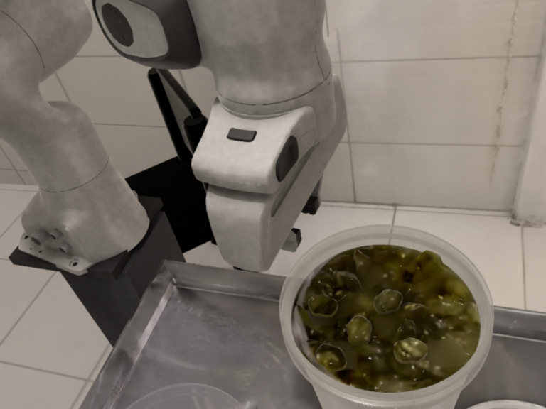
Input: Of the two, the spot at [274, 192] and the pickle slice located at [360, 331], which is closest to the camera?
Output: spot at [274, 192]
Input: Verify: the spot at [545, 403] has smaller depth from the camera than the spot at [246, 336]. Return a boolean.
Output: True
Input: Which is closest to the camera between the spot at [137, 189] and the spot at [30, 71]?
Output: spot at [30, 71]
Input: Camera-to-spot at [29, 36] range, in centimetres? Just the number.
Output: 60.1
